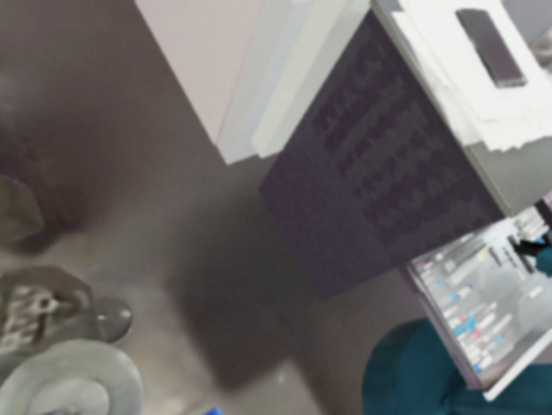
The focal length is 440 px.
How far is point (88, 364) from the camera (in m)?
1.044
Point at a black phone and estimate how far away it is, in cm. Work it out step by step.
Location: (478, 25)
Opposite edges: (469, 9), (513, 87)
Apparent size = sqrt((513 - 469)^2 + (87 - 9)^2) = 90 px
Physical size ≈ 17.5 cm
Distance = focal length * physical size / apparent size = 440 * 17.5 / 90 = 85.6 cm
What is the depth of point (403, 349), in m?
1.384
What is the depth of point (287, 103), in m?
1.039
